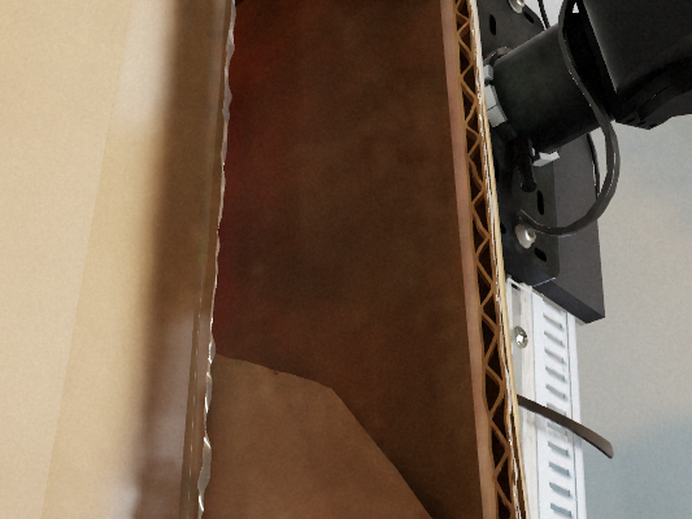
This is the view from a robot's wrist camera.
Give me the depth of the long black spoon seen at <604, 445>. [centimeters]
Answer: 50.5cm, roughly.
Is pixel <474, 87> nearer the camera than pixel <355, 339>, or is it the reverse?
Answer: The nearer one is pixel <474, 87>.
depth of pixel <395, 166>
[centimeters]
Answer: Depth: 21.8cm.
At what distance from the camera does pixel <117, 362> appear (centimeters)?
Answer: Depth: 12.3cm.
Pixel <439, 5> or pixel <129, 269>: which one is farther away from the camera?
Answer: The more distant is pixel <439, 5>.
